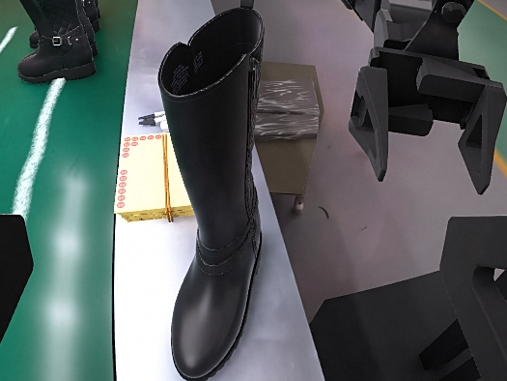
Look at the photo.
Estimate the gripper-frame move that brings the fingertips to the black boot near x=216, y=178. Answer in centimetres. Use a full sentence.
In the end effector's own frame, reaching the black boot near x=216, y=178 takes a move of 2.3 centimetres left, 4.8 centimetres down and 21.9 centimetres forward.

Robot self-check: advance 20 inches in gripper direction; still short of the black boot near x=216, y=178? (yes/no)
No

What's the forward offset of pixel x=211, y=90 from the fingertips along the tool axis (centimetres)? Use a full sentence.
The forward offset of pixel x=211, y=90 from the gripper's fingertips along the tool axis is 17.2 centimetres.

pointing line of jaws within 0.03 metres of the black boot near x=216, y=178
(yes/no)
No

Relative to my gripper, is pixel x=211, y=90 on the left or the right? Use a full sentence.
Relative to my fingers, pixel x=211, y=90 is on my left.

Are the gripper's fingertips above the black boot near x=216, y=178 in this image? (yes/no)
No.

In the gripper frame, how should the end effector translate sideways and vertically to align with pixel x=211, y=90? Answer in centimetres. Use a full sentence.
The alignment correction needed for pixel x=211, y=90 in gripper coordinates is 2.1 centimetres left and 2.4 centimetres up.

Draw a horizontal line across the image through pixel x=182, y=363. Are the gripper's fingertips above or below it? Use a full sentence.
In the image, the gripper's fingertips are above pixel x=182, y=363.

